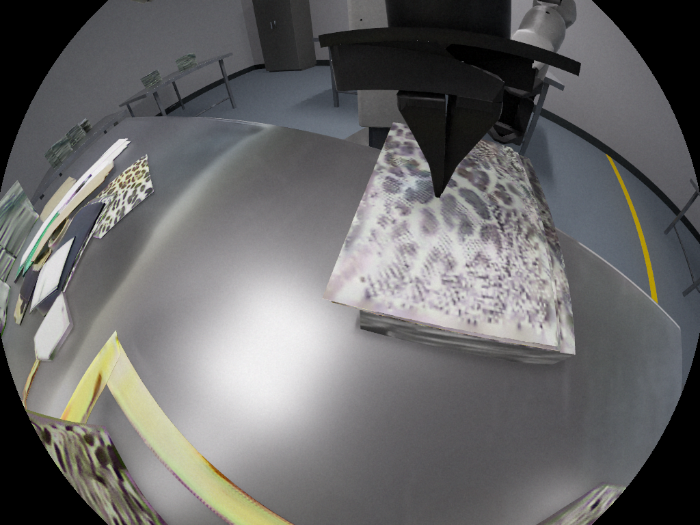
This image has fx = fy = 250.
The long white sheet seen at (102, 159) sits 39.1 centimetres from the camera.
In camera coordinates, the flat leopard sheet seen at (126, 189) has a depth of 25.7 centimetres.
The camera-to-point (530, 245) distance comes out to 12.4 centimetres.
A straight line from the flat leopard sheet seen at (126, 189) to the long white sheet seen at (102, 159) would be 41.4 centimetres long.
